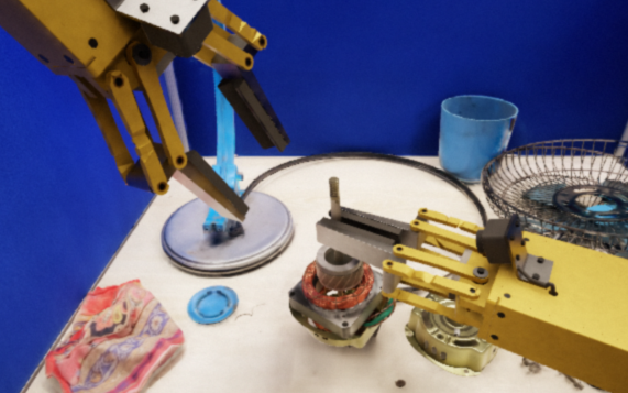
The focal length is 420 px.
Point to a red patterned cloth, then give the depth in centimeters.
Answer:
(123, 341), 43.9 centimeters

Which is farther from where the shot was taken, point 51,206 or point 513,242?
point 51,206

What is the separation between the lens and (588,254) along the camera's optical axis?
11.76 inches

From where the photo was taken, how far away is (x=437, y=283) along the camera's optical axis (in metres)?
0.292

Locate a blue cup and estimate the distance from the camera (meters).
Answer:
(470,123), 0.651 meters

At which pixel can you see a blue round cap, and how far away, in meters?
(219,308), 0.497 meters

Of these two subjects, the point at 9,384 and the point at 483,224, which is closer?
the point at 9,384

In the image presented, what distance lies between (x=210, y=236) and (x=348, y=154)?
33.2cm

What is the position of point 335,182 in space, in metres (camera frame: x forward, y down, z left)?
(0.343, -0.011, -0.018)

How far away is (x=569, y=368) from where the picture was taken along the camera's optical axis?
26.5cm

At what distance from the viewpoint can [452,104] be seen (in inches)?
28.88

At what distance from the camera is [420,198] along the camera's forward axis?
2.243ft

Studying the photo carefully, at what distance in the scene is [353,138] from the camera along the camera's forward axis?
2.618 ft

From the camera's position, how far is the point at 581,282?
0.279m

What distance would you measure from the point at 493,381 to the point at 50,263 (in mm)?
481

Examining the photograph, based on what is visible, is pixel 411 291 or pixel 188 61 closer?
pixel 411 291

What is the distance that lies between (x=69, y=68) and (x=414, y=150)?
68.3cm

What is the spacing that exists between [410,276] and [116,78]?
224 millimetres

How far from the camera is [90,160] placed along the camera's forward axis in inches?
21.06

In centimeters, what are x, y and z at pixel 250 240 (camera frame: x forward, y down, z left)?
(57.7, 6.1, 8.8)

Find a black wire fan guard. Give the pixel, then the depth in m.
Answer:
[559,198], 0.609 m
